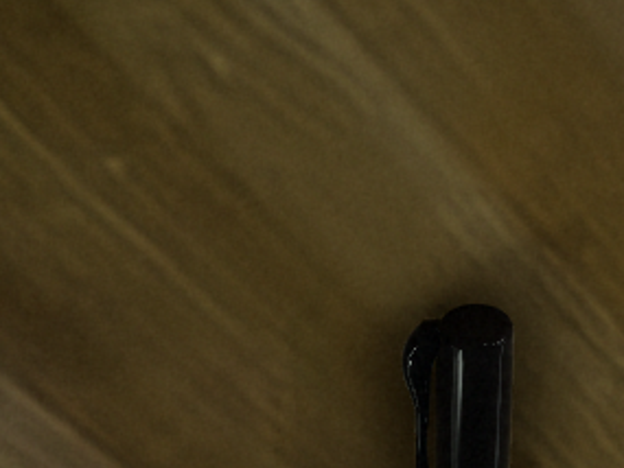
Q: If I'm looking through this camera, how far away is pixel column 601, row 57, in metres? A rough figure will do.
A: 0.19 m.
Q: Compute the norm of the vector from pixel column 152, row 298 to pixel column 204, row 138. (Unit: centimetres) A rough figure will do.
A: 3 cm.
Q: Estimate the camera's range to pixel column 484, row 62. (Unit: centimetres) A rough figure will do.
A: 19 cm.
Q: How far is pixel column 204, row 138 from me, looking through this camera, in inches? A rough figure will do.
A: 8 in.
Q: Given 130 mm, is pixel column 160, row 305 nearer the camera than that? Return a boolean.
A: False
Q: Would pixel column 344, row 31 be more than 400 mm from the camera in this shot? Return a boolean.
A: False
